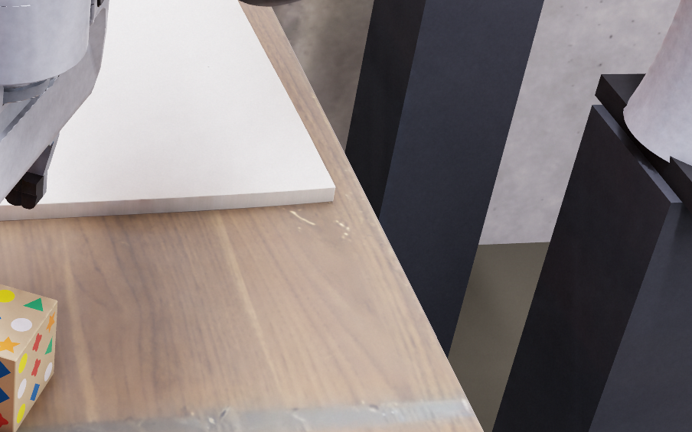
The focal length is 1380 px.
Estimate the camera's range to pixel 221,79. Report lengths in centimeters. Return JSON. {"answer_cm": 105.2}
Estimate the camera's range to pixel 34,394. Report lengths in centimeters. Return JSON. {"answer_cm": 75.2}
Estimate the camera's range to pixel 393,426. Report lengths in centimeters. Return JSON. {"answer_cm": 79.0}
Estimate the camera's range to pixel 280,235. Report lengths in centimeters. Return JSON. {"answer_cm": 92.2}
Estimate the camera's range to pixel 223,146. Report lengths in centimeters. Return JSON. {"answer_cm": 97.6}
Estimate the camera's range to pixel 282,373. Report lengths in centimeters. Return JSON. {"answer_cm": 81.1}
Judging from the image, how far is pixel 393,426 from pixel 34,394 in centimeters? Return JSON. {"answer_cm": 20.2}
